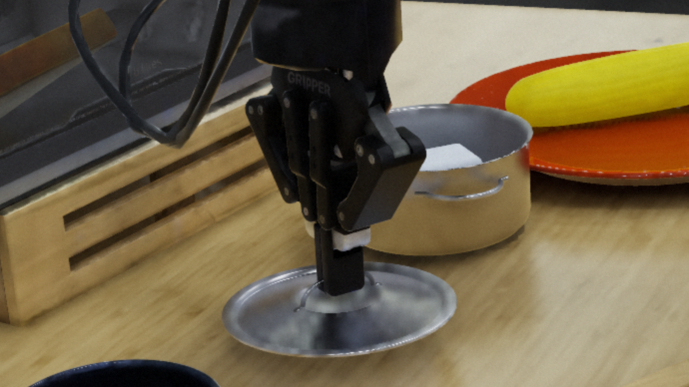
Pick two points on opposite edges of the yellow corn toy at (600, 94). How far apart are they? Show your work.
Physical size ≈ 4.1 cm
Opposite edges: (594, 59), (605, 119)
Apparent size = √((605 − 594)² + (119 − 59)²) = 61 px
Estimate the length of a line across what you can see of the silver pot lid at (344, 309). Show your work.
Physical size ≈ 12.1 cm
Opposite edges: (221, 317), (457, 302)
Apparent size = √((457 − 221)² + (317 − 302)²) = 236 px
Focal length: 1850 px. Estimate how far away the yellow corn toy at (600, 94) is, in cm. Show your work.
Depth = focal length × physical size ÷ apparent size = 1850 × 4.1 ÷ 61 = 124.3 cm
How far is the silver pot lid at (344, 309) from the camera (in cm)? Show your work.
Depth = focal length × physical size ÷ apparent size = 1850 × 12.1 ÷ 236 = 94.9 cm
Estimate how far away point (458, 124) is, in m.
1.146
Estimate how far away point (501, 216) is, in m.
1.065
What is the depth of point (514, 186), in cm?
106.7
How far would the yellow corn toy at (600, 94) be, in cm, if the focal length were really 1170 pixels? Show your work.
Depth = focal length × physical size ÷ apparent size = 1170 × 4.1 ÷ 61 = 78.6 cm
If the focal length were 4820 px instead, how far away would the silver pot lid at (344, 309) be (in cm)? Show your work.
Depth = focal length × physical size ÷ apparent size = 4820 × 12.1 ÷ 236 = 247.1 cm
